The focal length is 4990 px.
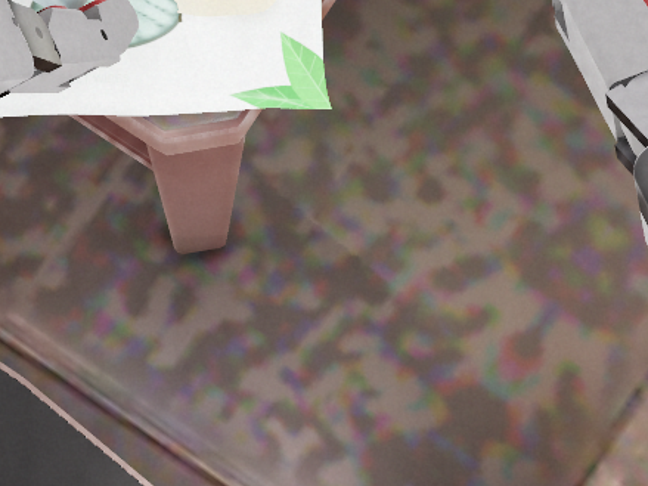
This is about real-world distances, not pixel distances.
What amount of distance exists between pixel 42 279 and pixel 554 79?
33.4cm

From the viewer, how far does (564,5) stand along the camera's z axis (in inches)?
75.85

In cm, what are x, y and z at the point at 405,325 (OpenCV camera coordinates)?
(4.9, 5.0, 301.2)

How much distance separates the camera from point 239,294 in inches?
118.57

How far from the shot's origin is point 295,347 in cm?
300.9

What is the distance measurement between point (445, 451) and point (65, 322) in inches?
9.49

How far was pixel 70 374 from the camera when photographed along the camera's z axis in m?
3.003

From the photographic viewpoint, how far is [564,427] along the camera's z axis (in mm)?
3007

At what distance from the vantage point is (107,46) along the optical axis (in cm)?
236.2

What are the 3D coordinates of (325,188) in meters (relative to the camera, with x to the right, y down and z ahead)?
(0.001, -0.033, 3.020)

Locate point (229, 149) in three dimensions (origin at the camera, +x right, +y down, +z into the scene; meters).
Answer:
(-0.050, -0.049, 2.645)

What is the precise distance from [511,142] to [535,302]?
0.098 m

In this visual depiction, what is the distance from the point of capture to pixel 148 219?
3016 mm

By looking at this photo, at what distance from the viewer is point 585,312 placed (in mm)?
3015

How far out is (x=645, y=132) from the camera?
187.0cm

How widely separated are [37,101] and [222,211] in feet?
1.349
